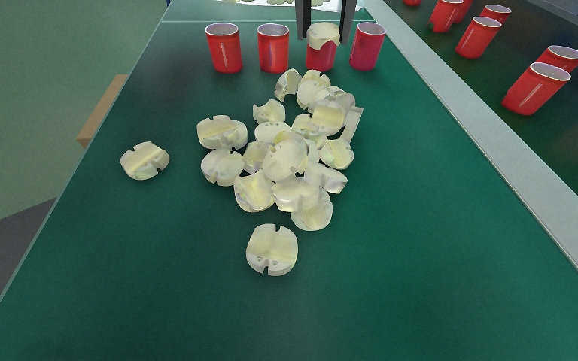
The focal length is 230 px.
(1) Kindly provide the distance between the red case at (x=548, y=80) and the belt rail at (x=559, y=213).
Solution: Best guess: 127 mm.
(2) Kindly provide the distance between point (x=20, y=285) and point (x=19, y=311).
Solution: Best guess: 13 mm.
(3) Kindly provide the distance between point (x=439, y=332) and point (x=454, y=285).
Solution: Best guess: 26 mm.
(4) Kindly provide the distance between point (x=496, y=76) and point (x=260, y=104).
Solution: Best guess: 275 mm.
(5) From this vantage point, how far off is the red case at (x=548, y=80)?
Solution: Estimated at 197 mm.
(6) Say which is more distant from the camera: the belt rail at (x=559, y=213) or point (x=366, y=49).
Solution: It would be point (x=366, y=49).
